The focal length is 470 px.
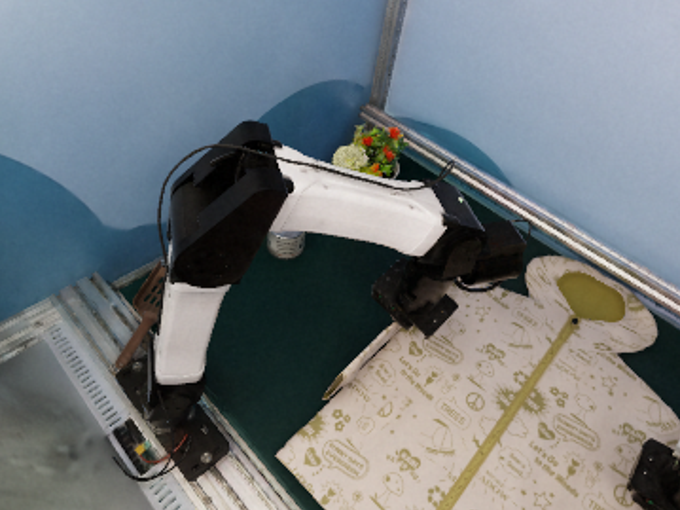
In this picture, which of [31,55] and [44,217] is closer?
[31,55]

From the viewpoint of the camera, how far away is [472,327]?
0.836m

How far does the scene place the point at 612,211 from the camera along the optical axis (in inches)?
35.20

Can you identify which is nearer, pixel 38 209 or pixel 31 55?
pixel 31 55

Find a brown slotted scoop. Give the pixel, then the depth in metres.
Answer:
[141, 306], 0.784 metres

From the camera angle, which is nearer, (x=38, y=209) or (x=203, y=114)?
(x=38, y=209)

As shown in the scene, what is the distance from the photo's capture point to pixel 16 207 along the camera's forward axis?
64.3 centimetres

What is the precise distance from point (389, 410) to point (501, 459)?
169mm

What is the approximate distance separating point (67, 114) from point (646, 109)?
0.880 m

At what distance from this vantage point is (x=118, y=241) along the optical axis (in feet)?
2.704

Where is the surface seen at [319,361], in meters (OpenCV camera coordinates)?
(-0.038, 0.174, 0.764)

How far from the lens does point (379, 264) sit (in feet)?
3.029

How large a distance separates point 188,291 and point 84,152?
1.293ft

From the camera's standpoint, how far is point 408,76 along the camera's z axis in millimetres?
1067

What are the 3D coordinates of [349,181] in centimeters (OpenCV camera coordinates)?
(0.6, -6.5, 41.4)

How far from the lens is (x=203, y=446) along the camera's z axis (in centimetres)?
63.5

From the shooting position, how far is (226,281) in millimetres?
410

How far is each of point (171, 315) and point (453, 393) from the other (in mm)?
472
